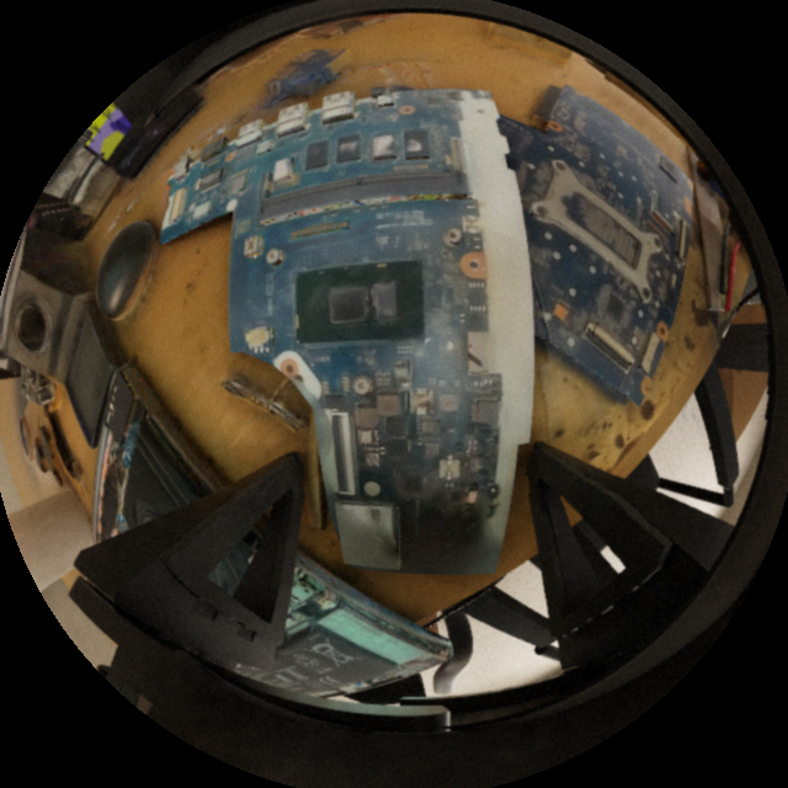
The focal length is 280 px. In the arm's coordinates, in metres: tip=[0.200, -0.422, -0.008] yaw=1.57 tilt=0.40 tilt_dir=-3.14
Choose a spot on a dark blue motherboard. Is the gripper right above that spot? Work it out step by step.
Dark blue motherboard: pixel (616, 277)
Going straight down, the gripper lands at: (414, 461)
Error right in the image: about 0.079 m
Error up in the image: about 0.066 m
Image right, in the arm's axes = (cos(yaw), sin(yaw)) = (cos(1.57), sin(1.57)) = (0.001, 1.000)
Image up, in the arm's axes = (-sin(yaw), cos(yaw)) = (-1.000, 0.001)
Move = error right * image right + error up * image up = 0.079 * (0.001, 1.000) + 0.066 * (-1.000, 0.001) = (-0.066, 0.079) m
Target = tip + move = (0.200, -0.422) + (-0.066, 0.079) = (0.134, -0.343) m
Length of the move = sqrt((-0.066)^2 + 0.079^2) = 0.103 m
Lined up (within 0.02 m)? 0.103 >= 0.02, so no
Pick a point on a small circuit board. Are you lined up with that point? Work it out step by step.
Small circuit board: pixel (313, 88)
Going straight down, the gripper lands at: (414, 461)
Error right in the image: about -0.039 m
Error up in the image: about 0.182 m
Image right, in the arm's axes = (cos(yaw), sin(yaw)) = (cos(1.57), sin(1.57)) = (0.001, 1.000)
Image up, in the arm's axes = (-sin(yaw), cos(yaw)) = (-1.000, 0.001)
Move = error right * image right + error up * image up = -0.039 * (0.001, 1.000) + 0.182 * (-1.000, 0.001) = (-0.182, -0.039) m
Target = tip + move = (0.200, -0.422) + (-0.182, -0.039) = (0.018, -0.461) m
Length of the move = sqrt((-0.182)^2 + (-0.039)^2) = 0.186 m
Lined up (within 0.02 m)? 0.186 >= 0.02, so no
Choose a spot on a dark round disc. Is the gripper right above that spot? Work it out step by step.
Dark round disc: pixel (115, 292)
Going straight down, the gripper lands at: (414, 461)
Error right in the image: about -0.146 m
Error up in the image: about 0.085 m
Image right, in the arm's axes = (cos(yaw), sin(yaw)) = (cos(1.57), sin(1.57)) = (0.001, 1.000)
Image up, in the arm's axes = (-sin(yaw), cos(yaw)) = (-1.000, 0.001)
Move = error right * image right + error up * image up = -0.146 * (0.001, 1.000) + 0.085 * (-1.000, 0.001) = (-0.085, -0.146) m
Target = tip + move = (0.200, -0.422) + (-0.085, -0.146) = (0.115, -0.568) m
Length of the move = sqrt((-0.085)^2 + (-0.146)^2) = 0.169 m
Lined up (within 0.02 m)? 0.169 >= 0.02, so no
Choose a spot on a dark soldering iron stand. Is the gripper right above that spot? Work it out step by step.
Dark soldering iron stand: pixel (91, 350)
Going straight down, the gripper lands at: (414, 461)
Error right in the image: about -0.188 m
Error up in the image: about 0.060 m
Image right, in the arm's axes = (cos(yaw), sin(yaw)) = (cos(1.57), sin(1.57)) = (0.001, 1.000)
Image up, in the arm's axes = (-sin(yaw), cos(yaw)) = (-1.000, 0.001)
Move = error right * image right + error up * image up = -0.188 * (0.001, 1.000) + 0.060 * (-1.000, 0.001) = (-0.060, -0.188) m
Target = tip + move = (0.200, -0.422) + (-0.060, -0.188) = (0.140, -0.610) m
Length of the move = sqrt((-0.060)^2 + (-0.188)^2) = 0.197 m
Lined up (within 0.02 m)? 0.197 >= 0.02, so no
